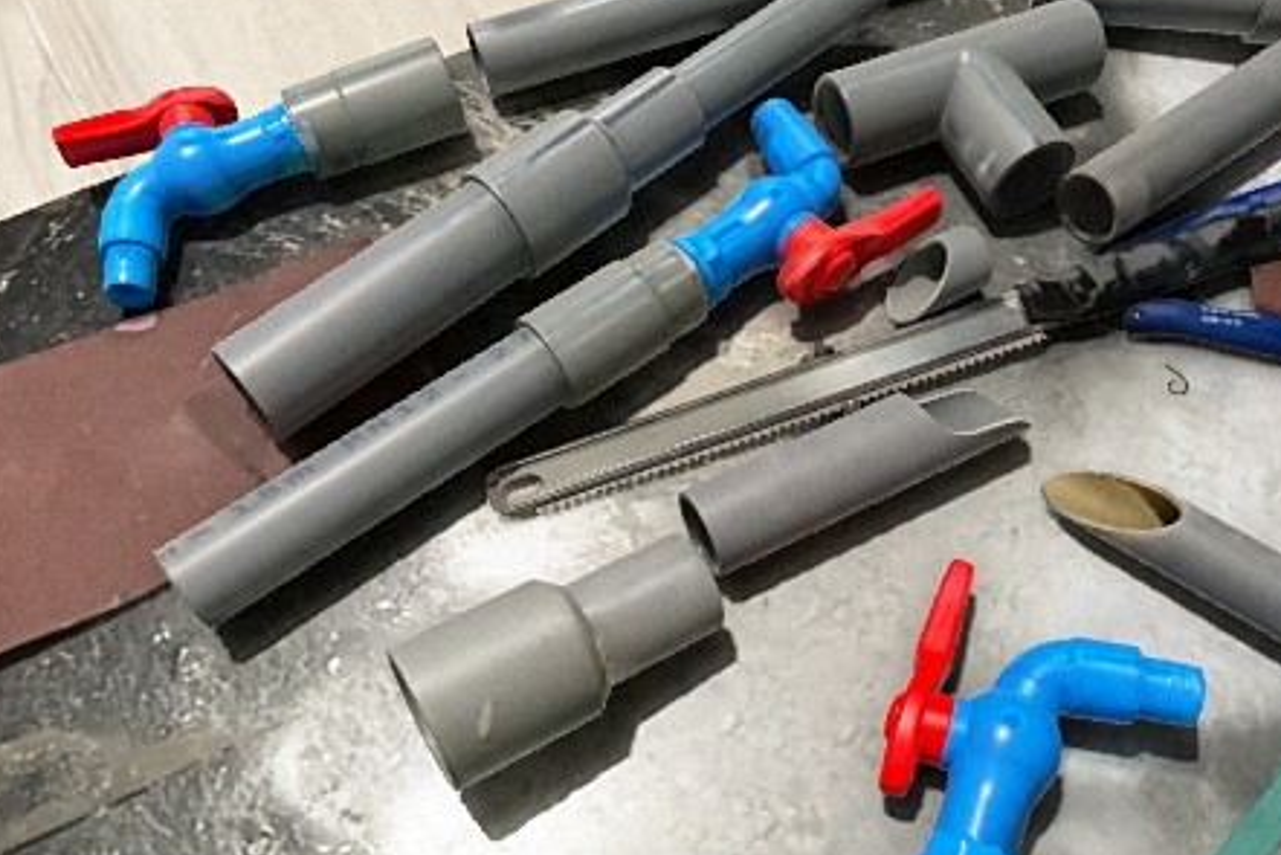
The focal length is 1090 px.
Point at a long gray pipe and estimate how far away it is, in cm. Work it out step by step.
Pixel: (427, 259)
Edge pixels: (527, 130), (596, 234)
Apparent span = √((596 − 527)² + (234 − 130)²) = 125 px
Physical span ≈ 4.0 cm
Distance = focal length × physical span / apparent span = 1090 × 4.0 / 125 = 34.9 cm
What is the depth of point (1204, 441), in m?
0.345
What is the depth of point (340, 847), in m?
0.292
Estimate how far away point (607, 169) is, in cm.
35.7
